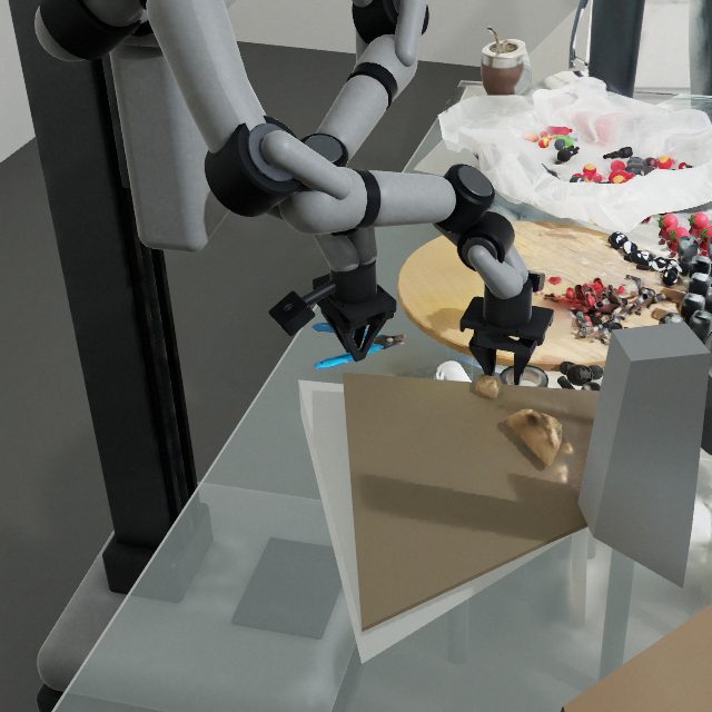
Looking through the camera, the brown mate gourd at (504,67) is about 7 ft away.
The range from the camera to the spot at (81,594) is 7 ft.
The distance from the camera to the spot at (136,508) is 7 ft.
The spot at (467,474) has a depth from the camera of 4 ft.
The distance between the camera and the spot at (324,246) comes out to 5 ft.
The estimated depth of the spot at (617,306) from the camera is 6 ft.
